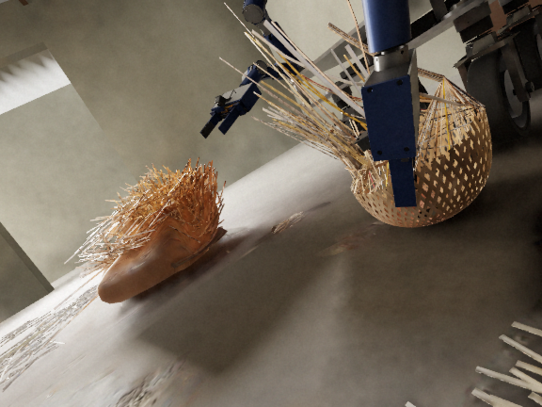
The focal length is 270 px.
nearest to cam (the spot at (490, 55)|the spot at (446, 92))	The spot at (446, 92)
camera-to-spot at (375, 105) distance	28 cm
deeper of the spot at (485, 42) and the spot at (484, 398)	The spot at (485, 42)
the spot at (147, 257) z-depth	79 cm
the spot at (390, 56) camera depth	30 cm
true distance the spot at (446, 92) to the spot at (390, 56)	16 cm
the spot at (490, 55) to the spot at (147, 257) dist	93 cm
